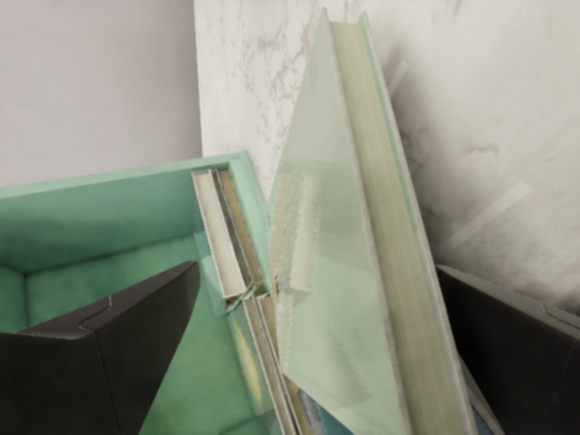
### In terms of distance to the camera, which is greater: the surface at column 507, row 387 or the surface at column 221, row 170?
surface at column 221, row 170

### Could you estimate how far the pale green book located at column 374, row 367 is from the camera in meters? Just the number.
0.080

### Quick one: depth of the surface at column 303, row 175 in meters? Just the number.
0.151

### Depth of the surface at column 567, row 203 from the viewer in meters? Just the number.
0.091

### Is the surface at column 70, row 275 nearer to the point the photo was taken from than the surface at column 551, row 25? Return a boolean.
False

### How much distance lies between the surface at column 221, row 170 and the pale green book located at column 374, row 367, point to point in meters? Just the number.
0.340

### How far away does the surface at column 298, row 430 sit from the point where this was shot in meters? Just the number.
0.280

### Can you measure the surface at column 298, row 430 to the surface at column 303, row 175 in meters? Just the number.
0.256

